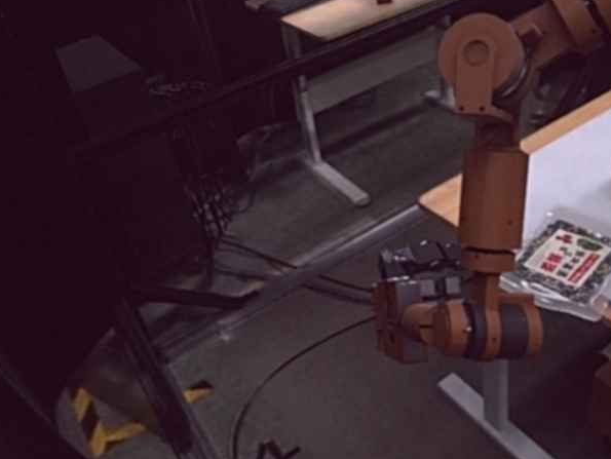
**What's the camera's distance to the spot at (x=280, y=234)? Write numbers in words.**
two hundred thirty-seven centimetres

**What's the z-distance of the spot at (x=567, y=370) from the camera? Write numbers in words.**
one hundred sixty-six centimetres

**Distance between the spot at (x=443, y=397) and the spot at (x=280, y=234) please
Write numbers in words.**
ninety-four centimetres

